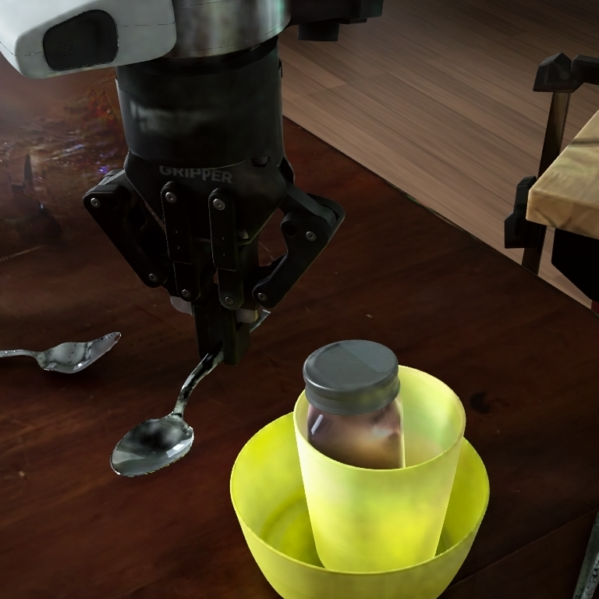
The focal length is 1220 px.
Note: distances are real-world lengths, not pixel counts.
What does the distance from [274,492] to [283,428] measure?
33 mm

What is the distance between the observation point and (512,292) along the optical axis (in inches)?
30.84

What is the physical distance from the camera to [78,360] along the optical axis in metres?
0.725

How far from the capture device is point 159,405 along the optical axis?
0.691 m

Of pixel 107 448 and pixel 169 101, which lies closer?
pixel 169 101

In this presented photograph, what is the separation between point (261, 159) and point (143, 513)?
0.631 ft

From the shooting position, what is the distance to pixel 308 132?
98.5cm

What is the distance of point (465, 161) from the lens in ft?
8.458

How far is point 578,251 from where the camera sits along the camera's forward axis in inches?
34.67

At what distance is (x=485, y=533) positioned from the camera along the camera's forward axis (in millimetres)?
602

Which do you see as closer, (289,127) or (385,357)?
(385,357)

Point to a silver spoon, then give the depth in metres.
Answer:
(147, 443), 0.592 metres

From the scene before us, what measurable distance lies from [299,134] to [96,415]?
0.375 meters

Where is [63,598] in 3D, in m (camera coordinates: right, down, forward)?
(-0.111, 0.140, 0.571)

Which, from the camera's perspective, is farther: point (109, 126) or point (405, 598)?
point (109, 126)

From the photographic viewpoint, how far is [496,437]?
2.178 feet

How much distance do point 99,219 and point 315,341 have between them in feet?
0.605

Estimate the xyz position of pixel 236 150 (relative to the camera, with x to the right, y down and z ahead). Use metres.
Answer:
(-0.028, -0.067, 0.543)
